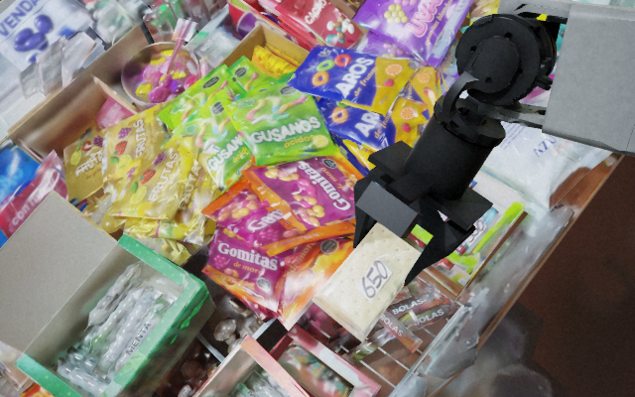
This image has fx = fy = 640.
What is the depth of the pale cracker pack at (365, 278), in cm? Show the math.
Actual size ≈ 5.7 cm
Endpoints: (344, 262), (393, 299)
Size in the image = √((393 - 344)² + (299 - 262)²) = 61 px
Distance from the camera = focal length × actual size / size in the image = 640 × 5.7 / 61 = 59.8 cm
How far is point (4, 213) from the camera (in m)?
0.80
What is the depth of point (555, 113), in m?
0.45
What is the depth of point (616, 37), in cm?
41.3
